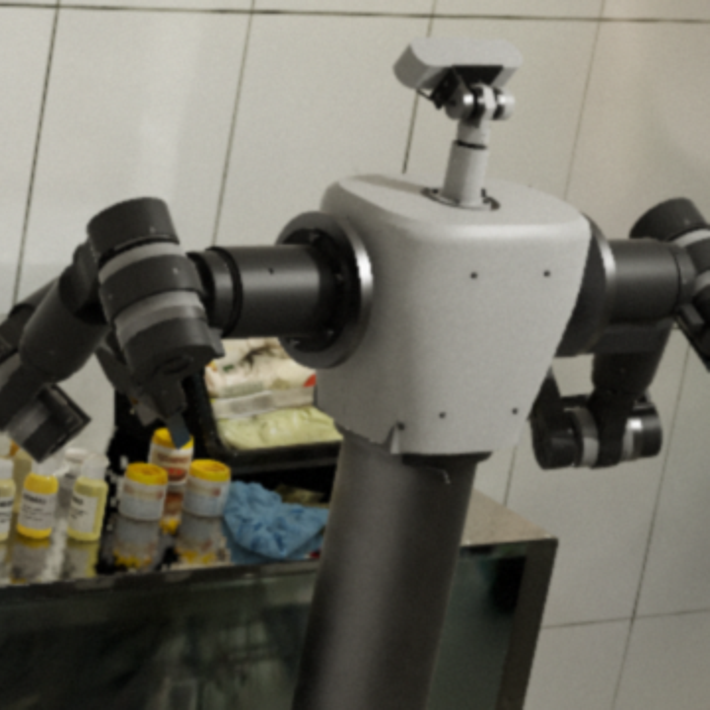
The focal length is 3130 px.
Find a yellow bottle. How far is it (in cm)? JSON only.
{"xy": [30, 513], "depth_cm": 390.1}
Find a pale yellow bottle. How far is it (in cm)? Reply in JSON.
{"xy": [85, 490], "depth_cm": 390.7}
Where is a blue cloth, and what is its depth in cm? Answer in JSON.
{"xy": [281, 523], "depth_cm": 401.9}
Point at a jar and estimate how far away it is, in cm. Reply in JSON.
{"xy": [198, 496], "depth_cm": 406.7}
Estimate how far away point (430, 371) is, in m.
3.475
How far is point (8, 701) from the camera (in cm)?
379.8
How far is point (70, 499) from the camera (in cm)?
406.2
